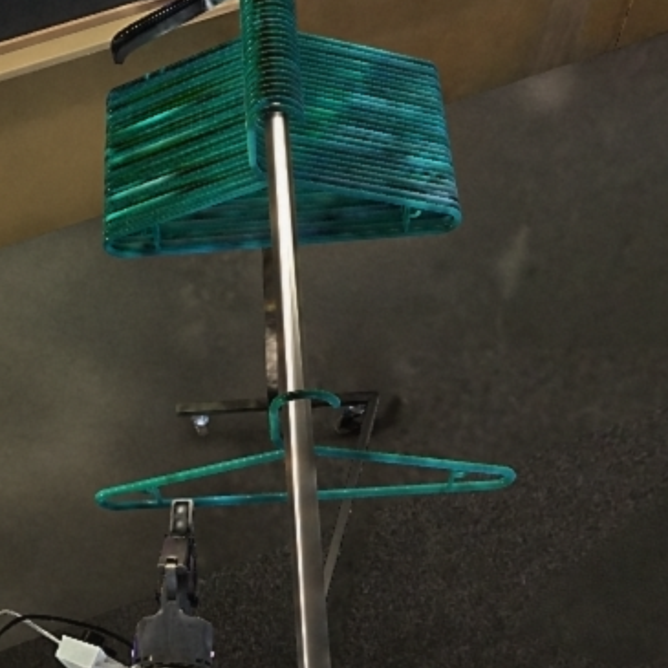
Input: depth from camera for the teal hanger seen at (x=359, y=454)
Output: around 96.4 cm
Input: Estimate depth: the black hanger seen at (x=193, y=2).
Output: around 134.5 cm
Input: Which one is less deep in the scene, the spot at (x=290, y=72) or the spot at (x=379, y=112)?
Output: the spot at (x=290, y=72)
Input: Estimate how far from the lens the spot at (x=392, y=92) is.
Output: around 128.6 cm
Input: Which one is deeper in the image, the spot at (x=334, y=79) or the spot at (x=427, y=460)?
Output: the spot at (x=334, y=79)
Input: Tell me how far it is between the black hanger seen at (x=193, y=2) and the teal hanger seen at (x=359, y=454).
Output: around 68.6 cm
